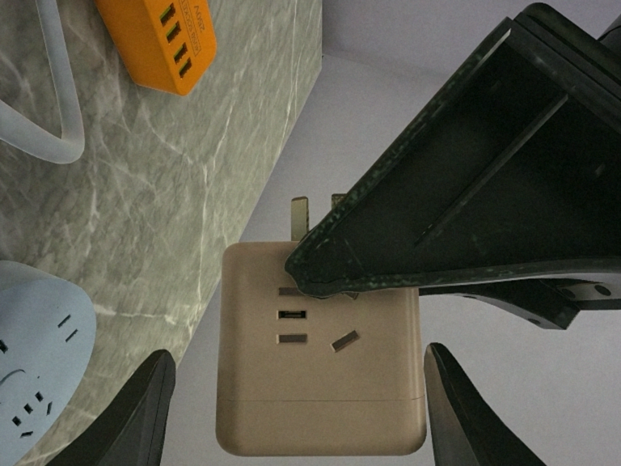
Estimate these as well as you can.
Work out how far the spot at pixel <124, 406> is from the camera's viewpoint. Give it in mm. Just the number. 102
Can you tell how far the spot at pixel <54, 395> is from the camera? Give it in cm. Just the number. 20.1
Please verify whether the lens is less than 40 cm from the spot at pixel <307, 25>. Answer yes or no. no
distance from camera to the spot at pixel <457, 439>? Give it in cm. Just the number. 10.1
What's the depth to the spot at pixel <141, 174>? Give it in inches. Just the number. 10.3
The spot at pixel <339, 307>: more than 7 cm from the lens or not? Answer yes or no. yes
